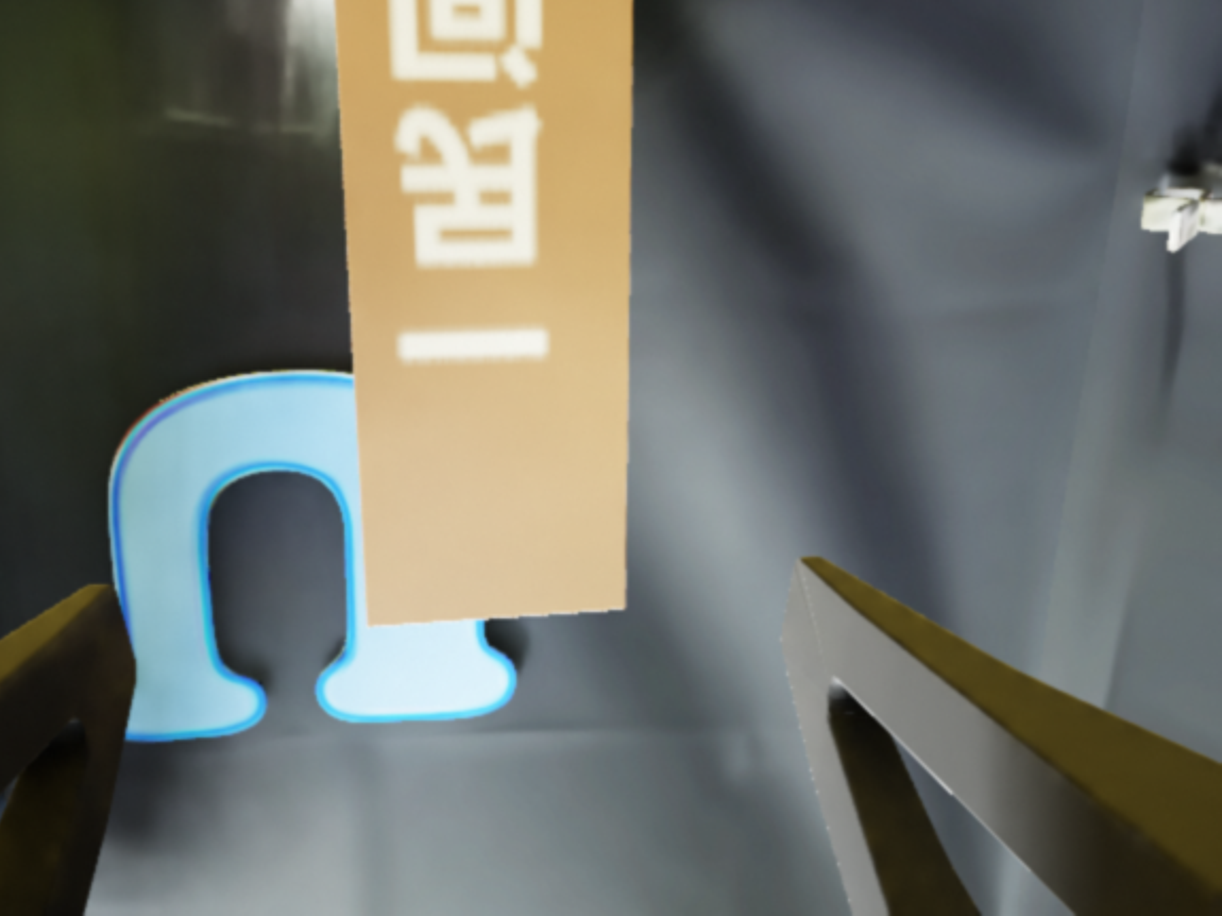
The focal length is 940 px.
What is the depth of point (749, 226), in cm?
74.5
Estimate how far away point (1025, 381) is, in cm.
79.2
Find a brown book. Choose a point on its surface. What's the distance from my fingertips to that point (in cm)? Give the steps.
Where the fingertips would meet: at (465, 610), depth ≈ 11.3 cm
Brown book: at (479, 477), depth ≈ 14.1 cm
Forward = object depth − fingertip depth = 14.1 − 11.3 = 2.8 cm
Right of the fingertips ≈ 0.0 cm
Down from the fingertips ≈ -1.4 cm
Straight-line distance = √(forward² + right² + down²) = √(2.8² + 0.0² + (-1.4)²) = 3.1 cm
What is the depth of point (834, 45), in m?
0.72
